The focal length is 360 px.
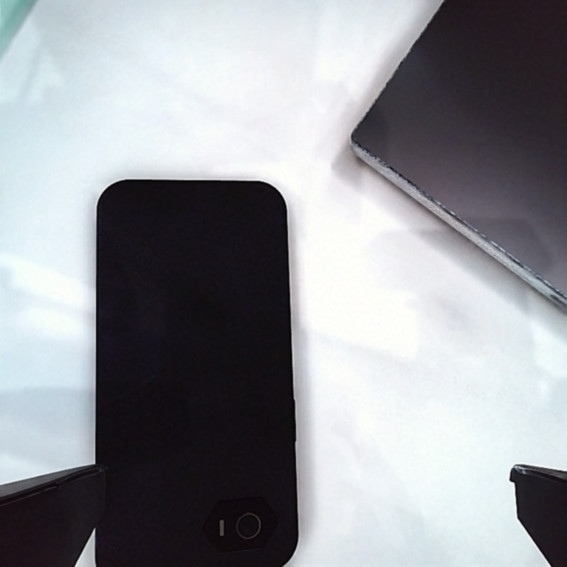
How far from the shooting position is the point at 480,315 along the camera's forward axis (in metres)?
0.178

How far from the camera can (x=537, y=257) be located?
165 mm

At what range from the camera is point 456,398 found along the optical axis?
6.80 inches

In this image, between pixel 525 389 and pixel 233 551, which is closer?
pixel 233 551

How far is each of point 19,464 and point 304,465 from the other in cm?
11.8

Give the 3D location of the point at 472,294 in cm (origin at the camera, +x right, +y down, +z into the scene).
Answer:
(9.3, 0.6, 17.8)

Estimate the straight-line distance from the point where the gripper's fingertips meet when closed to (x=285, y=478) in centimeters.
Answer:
7.7

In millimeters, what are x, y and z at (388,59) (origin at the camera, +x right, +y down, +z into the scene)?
(53, -113, 182)

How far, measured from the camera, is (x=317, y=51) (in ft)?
0.583

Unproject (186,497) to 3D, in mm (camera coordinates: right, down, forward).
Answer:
(-39, 86, 144)

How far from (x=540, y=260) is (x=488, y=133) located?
6.4cm

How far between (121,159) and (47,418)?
115 mm

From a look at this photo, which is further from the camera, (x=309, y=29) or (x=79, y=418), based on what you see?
(x=309, y=29)

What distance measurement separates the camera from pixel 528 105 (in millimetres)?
171

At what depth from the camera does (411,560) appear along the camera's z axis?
0.538 ft

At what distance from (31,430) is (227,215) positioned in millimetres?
121

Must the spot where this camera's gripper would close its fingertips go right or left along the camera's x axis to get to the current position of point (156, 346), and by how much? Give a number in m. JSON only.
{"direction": "left", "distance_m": 0.057}

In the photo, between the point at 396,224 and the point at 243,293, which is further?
the point at 396,224

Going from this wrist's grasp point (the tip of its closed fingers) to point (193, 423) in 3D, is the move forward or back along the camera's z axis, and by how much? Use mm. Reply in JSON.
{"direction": "forward", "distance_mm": 66}

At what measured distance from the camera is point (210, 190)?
0.508 feet

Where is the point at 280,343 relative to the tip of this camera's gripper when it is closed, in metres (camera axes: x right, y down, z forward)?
(-0.006, -0.021, 0.073)

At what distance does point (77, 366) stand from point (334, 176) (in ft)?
0.470

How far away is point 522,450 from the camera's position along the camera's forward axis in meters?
0.175

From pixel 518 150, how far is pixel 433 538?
0.184 metres

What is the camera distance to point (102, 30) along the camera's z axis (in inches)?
6.51
